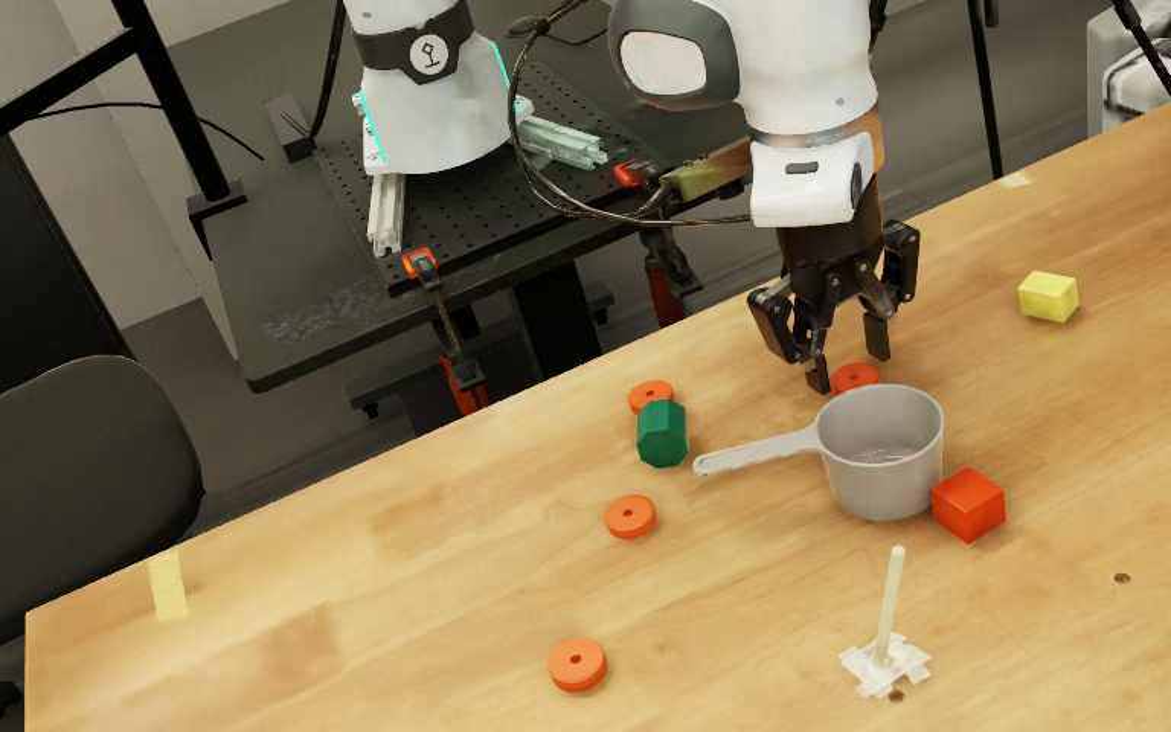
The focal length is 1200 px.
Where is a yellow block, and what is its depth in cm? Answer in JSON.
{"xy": [1043, 293], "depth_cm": 92.8}
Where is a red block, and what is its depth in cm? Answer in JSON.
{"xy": [967, 496], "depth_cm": 77.3}
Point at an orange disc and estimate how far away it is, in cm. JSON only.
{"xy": [635, 513], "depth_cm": 86.7}
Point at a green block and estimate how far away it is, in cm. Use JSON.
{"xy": [654, 443], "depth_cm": 90.1}
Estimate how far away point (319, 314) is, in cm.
114.3
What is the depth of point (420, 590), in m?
0.87
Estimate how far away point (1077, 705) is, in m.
0.67
